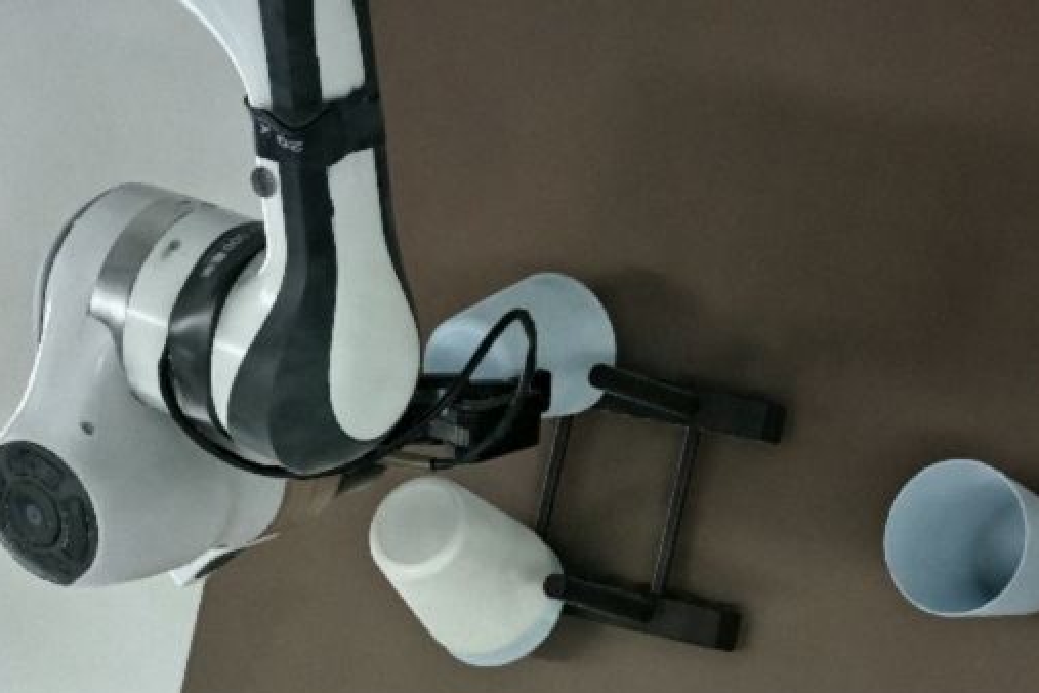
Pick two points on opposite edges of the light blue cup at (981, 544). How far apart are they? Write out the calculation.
Physical size ≈ 7.5 cm
Opposite edges: (981, 463), (981, 614)
Size in pixels = 614 - 463 = 151 px
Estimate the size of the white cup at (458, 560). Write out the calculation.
Physical size ≈ 10.3 cm
Opposite edges: (391, 493), (527, 629)
Size in pixels = sqrt((527 - 391)^2 + (629 - 493)^2) = 192 px
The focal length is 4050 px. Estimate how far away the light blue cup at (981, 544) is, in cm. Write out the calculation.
Depth = focal length * physical size / size in pixels = 4050 * 7.5 / 151 = 201.2 cm
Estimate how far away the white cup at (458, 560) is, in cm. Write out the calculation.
Depth = focal length * physical size / size in pixels = 4050 * 10.3 / 192 = 217.3 cm
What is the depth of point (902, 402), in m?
2.065
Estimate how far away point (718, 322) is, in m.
2.129
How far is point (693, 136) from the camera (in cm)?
215.3
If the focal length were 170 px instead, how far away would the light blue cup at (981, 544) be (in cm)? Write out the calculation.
Depth = focal length * physical size / size in pixels = 170 * 7.5 / 151 = 8.4 cm
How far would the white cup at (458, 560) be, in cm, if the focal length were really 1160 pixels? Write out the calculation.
Depth = focal length * physical size / size in pixels = 1160 * 10.3 / 192 = 62.2 cm
